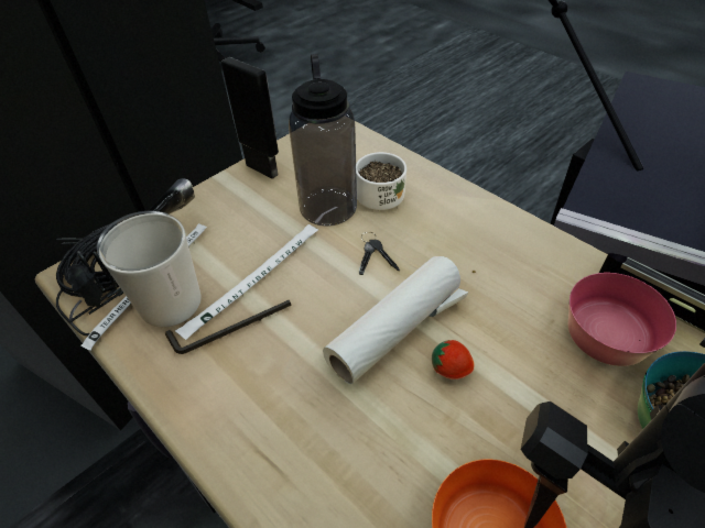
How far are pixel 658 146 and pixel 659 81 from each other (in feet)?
0.86

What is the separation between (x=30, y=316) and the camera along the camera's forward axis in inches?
46.97

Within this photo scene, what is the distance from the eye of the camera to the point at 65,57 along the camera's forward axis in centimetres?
108.3

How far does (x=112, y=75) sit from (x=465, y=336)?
3.213 ft

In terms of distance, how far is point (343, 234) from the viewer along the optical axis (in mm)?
785

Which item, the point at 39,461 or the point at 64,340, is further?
the point at 39,461

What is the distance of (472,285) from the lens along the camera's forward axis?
71.3cm

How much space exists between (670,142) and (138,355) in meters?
1.05

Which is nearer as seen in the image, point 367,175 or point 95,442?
point 367,175

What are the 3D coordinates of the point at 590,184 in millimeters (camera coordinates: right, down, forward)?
(444, -149, 977)

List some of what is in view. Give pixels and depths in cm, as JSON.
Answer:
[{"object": "black rectangular slab", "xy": [263, 136], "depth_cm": 81.0}, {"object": "red strawberry", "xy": [457, 364], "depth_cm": 59.2}, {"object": "pink bowl", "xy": [630, 328], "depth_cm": 65.6}, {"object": "tall white cup", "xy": [160, 250], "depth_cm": 68.7}, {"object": "dark clear water bottle", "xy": [312, 142], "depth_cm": 68.3}, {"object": "white paper towel roll", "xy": [386, 320], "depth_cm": 61.3}]

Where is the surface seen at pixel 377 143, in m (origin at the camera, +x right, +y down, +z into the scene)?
(0.044, -0.216, 0.939)

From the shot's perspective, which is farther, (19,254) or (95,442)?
(95,442)

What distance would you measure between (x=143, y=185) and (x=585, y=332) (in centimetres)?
113.2

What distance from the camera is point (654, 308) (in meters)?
0.64

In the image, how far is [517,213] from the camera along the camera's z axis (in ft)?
2.65

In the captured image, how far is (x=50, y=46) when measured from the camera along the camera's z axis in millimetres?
1018

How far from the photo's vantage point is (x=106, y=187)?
1.25 metres
